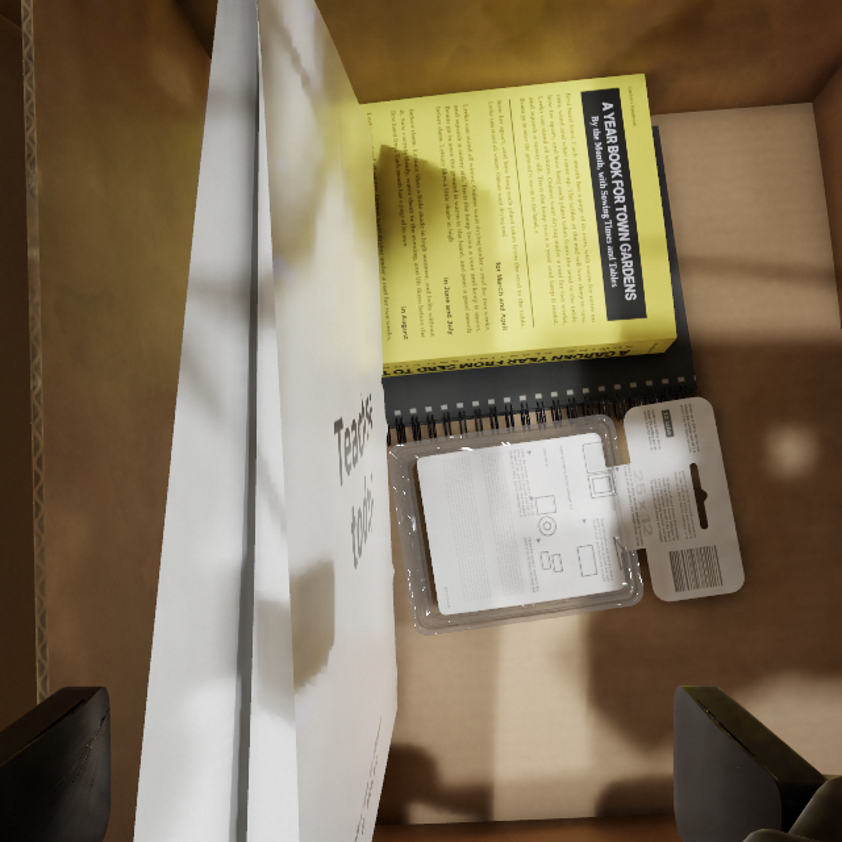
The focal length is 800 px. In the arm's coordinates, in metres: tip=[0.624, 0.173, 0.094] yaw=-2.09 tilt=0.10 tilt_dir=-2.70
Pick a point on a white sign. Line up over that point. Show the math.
White sign: pixel (307, 594)
Spot straight below the gripper: (370, 535)
Error right in the picture ~ -0.018 m
Error up in the picture ~ 0.006 m, after correcting for the viewing angle (in raw pixels, the point is below the landing spot)
Picture right, in the arm's axes = (cos(yaw), sin(yaw)) = (cos(-2.09), sin(-2.09)) = (-0.496, -0.868)
Picture up, in the arm's axes = (-sin(yaw), cos(yaw)) = (0.868, -0.496)
Move = error right * picture right + error up * picture up = -0.018 * (-0.496, -0.868) + 0.006 * (0.868, -0.496) = (0.014, 0.013) m
Target = tip + move = (0.624, 0.173) + (0.014, 0.013) = (0.638, 0.186) m
Length of the move = sqrt(0.014**2 + 0.013**2) = 0.019 m
Lined up already (within 0.02 m)? 0.019 < 0.02, so yes
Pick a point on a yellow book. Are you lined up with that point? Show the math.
Yellow book: pixel (495, 198)
Spot straight below the gripper: (370, 535)
Error right in the picture ~ 0.066 m
Error up in the picture ~ 0.155 m
Picture right, in the arm's axes = (cos(yaw), sin(yaw)) = (cos(-2.09), sin(-2.09)) = (-0.496, -0.868)
Picture up, in the arm's axes = (-sin(yaw), cos(yaw)) = (0.868, -0.496)
Move = error right * picture right + error up * picture up = 0.066 * (-0.496, -0.868) + 0.155 * (0.868, -0.496) = (0.102, -0.134) m
Target = tip + move = (0.624, 0.173) + (0.102, -0.134) = (0.726, 0.039) m
Length of the move = sqrt(0.102**2 + (-0.134)**2) = 0.168 m
Lined up (within 0.02 m)? 0.168 >= 0.02, so no
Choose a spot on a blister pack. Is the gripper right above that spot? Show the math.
Blister pack: pixel (542, 504)
Spot straight below the gripper: (370, 535)
Error right in the picture ~ 0.091 m
Error up in the picture ~ -0.001 m
Picture right, in the arm's axes = (cos(yaw), sin(yaw)) = (cos(-2.09), sin(-2.09)) = (-0.496, -0.868)
Picture up, in the arm's axes = (-sin(yaw), cos(yaw)) = (0.868, -0.496)
Move = error right * picture right + error up * picture up = 0.091 * (-0.496, -0.868) + (-0.001) * (0.868, -0.496) = (-0.046, -0.078) m
Target = tip + move = (0.624, 0.173) + (-0.046, -0.078) = (0.578, 0.095) m
Length of the move = sqrt((-0.046)**2 + (-0.078)**2) = 0.091 m
Lined up (within 0.02 m)? 0.091 >= 0.02, so no
